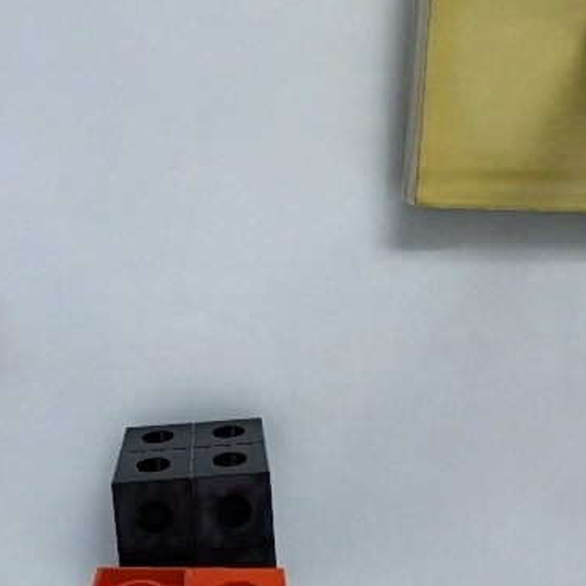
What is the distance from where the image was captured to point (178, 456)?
22.5 cm

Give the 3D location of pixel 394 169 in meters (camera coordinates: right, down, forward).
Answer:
(0.027, -0.033, 0.240)

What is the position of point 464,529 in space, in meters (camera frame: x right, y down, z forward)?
(0.049, 0.069, 0.263)

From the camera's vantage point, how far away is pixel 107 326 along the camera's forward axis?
0.24 m

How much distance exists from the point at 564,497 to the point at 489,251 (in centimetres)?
7.7

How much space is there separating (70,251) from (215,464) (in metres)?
0.07

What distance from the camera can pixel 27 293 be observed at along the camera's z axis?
237mm

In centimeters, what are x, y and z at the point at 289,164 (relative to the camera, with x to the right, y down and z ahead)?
(-0.1, -3.5, 23.7)

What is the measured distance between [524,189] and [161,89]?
96mm

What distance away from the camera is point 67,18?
223mm

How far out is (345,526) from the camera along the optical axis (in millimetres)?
260

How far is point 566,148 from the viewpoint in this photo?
0.22 metres

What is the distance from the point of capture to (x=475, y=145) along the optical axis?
0.22 metres

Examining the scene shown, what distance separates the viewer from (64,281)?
0.24 m

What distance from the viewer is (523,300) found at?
0.25m
